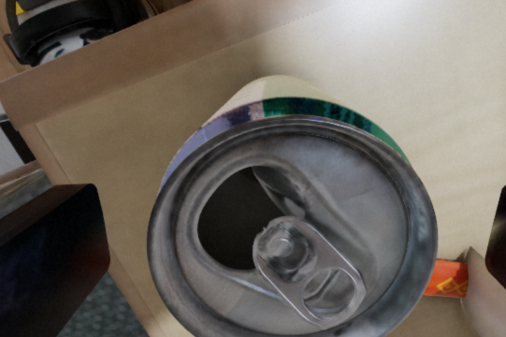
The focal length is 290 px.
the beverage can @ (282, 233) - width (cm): 5.5
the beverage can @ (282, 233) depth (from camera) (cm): 5.5
